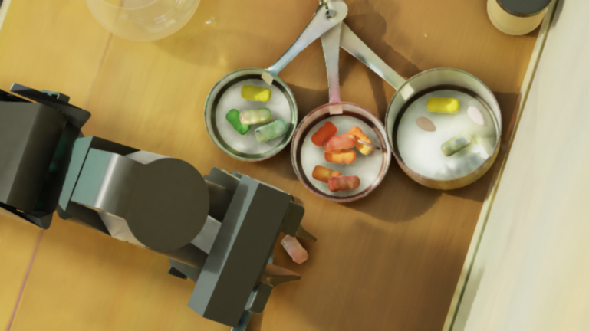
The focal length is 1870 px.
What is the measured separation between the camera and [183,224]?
1139mm

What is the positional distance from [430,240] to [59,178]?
31.5 cm

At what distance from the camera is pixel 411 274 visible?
1363mm

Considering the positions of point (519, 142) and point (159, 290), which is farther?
point (159, 290)

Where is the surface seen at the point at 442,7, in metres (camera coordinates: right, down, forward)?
(0.109, -0.117, 1.385)

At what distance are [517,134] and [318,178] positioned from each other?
0.495ft

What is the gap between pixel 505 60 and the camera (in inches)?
54.28

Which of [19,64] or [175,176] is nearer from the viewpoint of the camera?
[175,176]

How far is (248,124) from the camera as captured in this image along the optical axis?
1.368 m

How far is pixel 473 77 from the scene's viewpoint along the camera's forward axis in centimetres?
133.5

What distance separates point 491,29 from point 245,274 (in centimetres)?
33.0

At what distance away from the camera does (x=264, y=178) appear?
137.6 centimetres

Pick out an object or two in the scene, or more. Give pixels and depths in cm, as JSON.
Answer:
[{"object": "green jelly sweet", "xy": [264, 132], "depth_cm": 136.7}, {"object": "pink jelly sweet", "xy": [293, 251], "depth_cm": 136.2}, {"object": "red jelly sweet", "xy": [332, 129], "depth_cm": 136.8}]

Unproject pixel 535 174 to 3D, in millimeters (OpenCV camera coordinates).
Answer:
(146, 5, 1135)

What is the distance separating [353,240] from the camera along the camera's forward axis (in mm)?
1368

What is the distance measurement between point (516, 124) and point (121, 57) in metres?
0.298

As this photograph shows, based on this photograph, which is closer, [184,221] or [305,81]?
[184,221]

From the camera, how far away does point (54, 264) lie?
4.512ft
